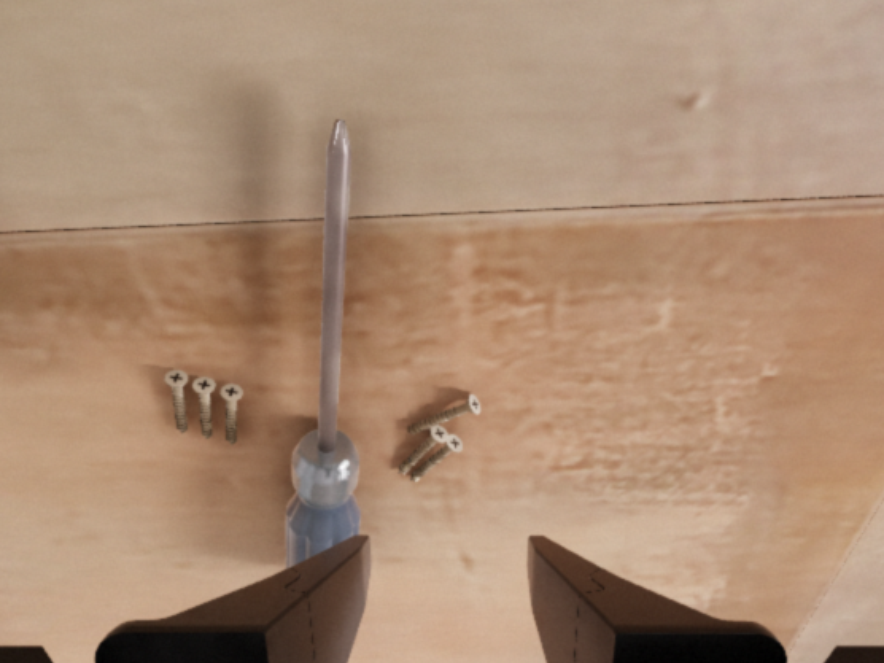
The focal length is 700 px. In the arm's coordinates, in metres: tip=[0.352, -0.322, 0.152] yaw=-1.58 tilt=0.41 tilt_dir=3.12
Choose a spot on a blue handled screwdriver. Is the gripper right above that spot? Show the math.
Blue handled screwdriver: at (307, 535)
Spot straight below the gripper: (452, 391)
Offset right in the image ≈ -0.052 m
Offset up in the image ≈ -0.047 m
Image right, in the arm's axes = (cos(yaw), sin(yaw)) = (cos(-1.58), sin(-1.58)) = (-0.009, -1.000)
Image up, in the arm's axes = (-sin(yaw), cos(yaw)) = (1.000, -0.009)
Move = offset right × image right + offset up × image up = -0.052 × (-0.009, -1.000) + (-0.047) × (1.000, -0.009) = (-0.047, 0.052) m
Target = tip + move = (0.352, -0.322) + (-0.047, 0.052) = (0.305, -0.270) m
Length of the move = √((-0.047)² + 0.052²) = 0.070 m
Lined up (within 0.02 m)? 0.070 ≥ 0.02, so no
